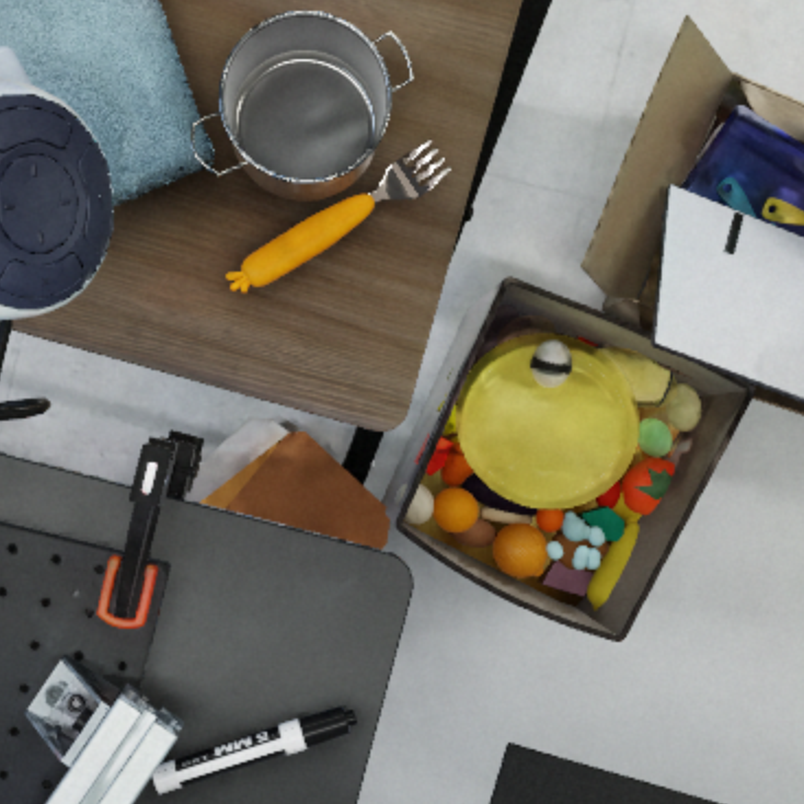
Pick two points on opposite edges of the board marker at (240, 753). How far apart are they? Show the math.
Real size ~ 12.1 cm
Opposite edges: (153, 783), (354, 716)
Apparent size = sqrt((354 - 153)**2 + (783 - 716)**2) = 212 px
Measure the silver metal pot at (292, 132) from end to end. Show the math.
Real size ~ 10.5 cm
Opposite edges: (260, 185), (345, 19)
Apparent size = sqrt((345 - 260)**2 + (185 - 19)**2) = 186 px
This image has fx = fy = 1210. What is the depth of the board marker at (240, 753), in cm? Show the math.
Distance from the camera = focal length * real size / apparent size = 1210 * 12.1 / 212 = 69.1 cm
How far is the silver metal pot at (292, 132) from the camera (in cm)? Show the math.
Distance from the camera = focal length * real size / apparent size = 1210 * 10.5 / 186 = 68.3 cm
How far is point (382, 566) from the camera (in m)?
0.710
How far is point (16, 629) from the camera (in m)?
0.689
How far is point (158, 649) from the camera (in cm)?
70.5
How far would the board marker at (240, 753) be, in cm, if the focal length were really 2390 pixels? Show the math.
Distance from the camera = focal length * real size / apparent size = 2390 * 12.1 / 212 = 136.4 cm
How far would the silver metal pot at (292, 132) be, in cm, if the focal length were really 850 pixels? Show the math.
Distance from the camera = focal length * real size / apparent size = 850 * 10.5 / 186 = 48.0 cm
